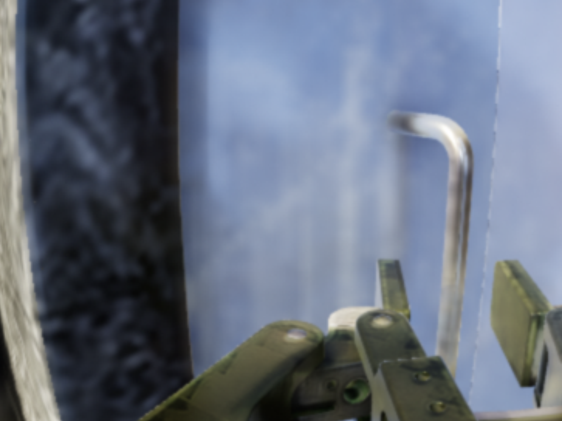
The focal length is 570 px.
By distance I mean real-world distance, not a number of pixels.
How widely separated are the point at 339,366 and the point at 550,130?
8.36 inches

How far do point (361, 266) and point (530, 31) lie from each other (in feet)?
0.46

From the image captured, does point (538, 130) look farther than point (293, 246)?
Yes

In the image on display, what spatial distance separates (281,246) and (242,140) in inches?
1.45

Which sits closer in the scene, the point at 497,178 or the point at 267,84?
the point at 267,84

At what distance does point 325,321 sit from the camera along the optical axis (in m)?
0.20

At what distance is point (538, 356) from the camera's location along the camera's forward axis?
12.8 centimetres

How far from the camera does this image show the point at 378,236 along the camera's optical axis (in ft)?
0.66

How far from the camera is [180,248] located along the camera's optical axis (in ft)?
0.45

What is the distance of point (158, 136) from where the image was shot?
12.6 cm

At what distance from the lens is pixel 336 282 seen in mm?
194

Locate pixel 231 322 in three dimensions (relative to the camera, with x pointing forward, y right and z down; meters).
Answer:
(0.171, -0.015, 0.034)

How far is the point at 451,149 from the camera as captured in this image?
17.2cm

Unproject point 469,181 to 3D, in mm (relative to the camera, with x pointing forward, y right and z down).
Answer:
(173, 59, -9)

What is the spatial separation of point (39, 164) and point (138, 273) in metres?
0.04

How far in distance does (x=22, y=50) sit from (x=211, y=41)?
0.06 m

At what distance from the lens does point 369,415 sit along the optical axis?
121 millimetres

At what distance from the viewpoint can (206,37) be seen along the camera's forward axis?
14.5cm

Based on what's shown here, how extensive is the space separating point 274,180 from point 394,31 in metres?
0.07

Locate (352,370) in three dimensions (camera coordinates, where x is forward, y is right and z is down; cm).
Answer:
(11.5, 1.4, 3.3)
